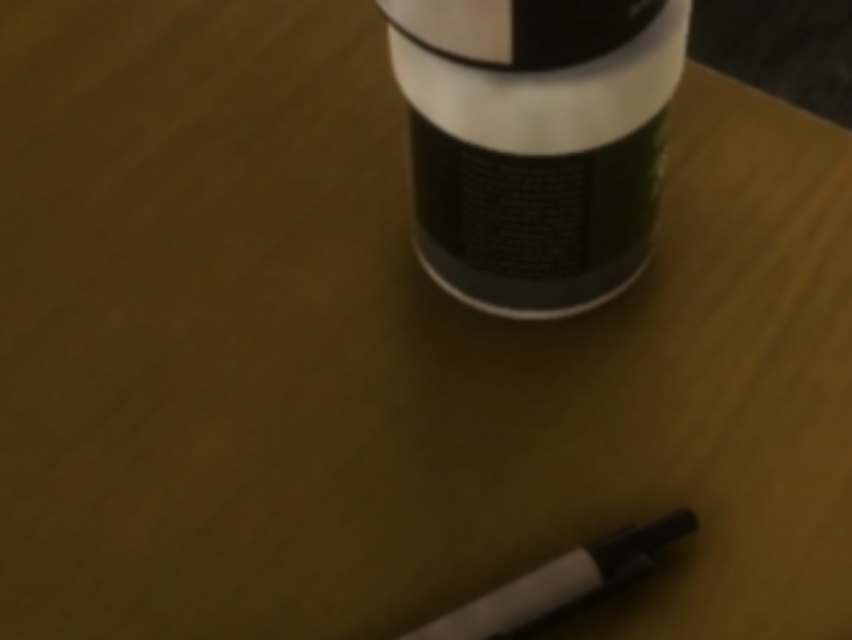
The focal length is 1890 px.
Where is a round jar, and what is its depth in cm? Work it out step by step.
Pixel: (499, 239)
Edge pixels: (410, 203), (661, 208)
Size in the image = sqrt((661 - 410)^2 + (208 - 203)^2) = 251 px
Actual size: about 5.5 cm
Depth = focal length * actual size / size in the image = 1890 * 5.5 / 251 = 41.4 cm
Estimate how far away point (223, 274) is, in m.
0.43
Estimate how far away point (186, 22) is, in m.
0.48
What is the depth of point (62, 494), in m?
0.39
